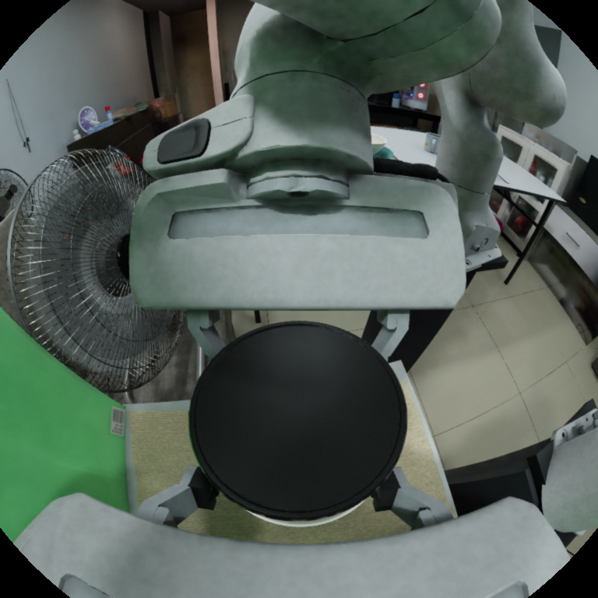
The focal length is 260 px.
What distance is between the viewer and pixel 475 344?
1.148m

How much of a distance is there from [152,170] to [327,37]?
0.388ft

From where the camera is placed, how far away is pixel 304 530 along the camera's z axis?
0.609 feet

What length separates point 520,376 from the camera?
39.23 inches

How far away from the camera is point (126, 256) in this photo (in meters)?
0.395

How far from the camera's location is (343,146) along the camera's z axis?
0.102 m

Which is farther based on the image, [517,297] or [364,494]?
[517,297]

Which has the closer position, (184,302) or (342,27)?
(342,27)

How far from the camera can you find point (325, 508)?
0.242 ft

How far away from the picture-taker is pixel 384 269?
129mm

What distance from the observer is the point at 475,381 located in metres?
1.014

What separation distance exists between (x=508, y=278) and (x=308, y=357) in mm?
1947

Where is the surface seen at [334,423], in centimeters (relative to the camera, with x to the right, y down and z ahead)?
(1.5, 5.2, 10.0)

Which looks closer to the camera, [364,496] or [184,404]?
[364,496]

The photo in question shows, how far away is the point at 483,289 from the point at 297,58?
5.861 feet

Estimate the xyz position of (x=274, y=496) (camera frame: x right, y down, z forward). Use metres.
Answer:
(-0.009, 0.075, 0.078)

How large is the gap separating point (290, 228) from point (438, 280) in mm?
86

